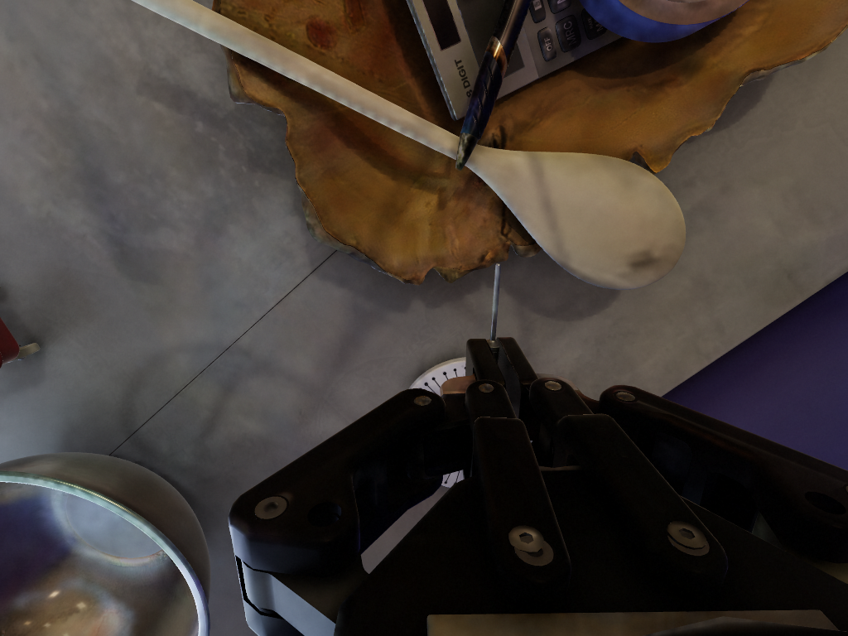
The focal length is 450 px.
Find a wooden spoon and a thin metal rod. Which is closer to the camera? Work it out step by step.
Wooden spoon: pixel (559, 203), depth ≈ 22.1 cm
Thin metal rod: pixel (490, 341), depth ≈ 16.3 cm
Depths: 16.3 < 22.1
Closer to the camera: thin metal rod
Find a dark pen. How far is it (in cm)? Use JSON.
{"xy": [485, 99], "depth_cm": 19.4}
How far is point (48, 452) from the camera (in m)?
0.32
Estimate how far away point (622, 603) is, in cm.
6.6
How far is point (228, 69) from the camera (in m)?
0.20
